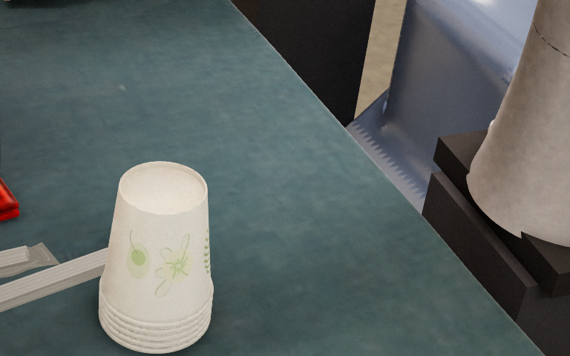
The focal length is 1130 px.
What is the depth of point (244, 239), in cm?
79.7
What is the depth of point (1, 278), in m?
0.73
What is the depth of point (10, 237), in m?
0.77
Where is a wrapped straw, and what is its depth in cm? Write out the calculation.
Location: (59, 272)
Edges: (49, 267), (58, 291)
Span in the image = √((58 - 49)² + (291 - 267)²) = 26 px
True span ≈ 1.7 cm
Depth = focal length × true span / span in the image = 1130 × 1.7 / 26 = 73.9 cm
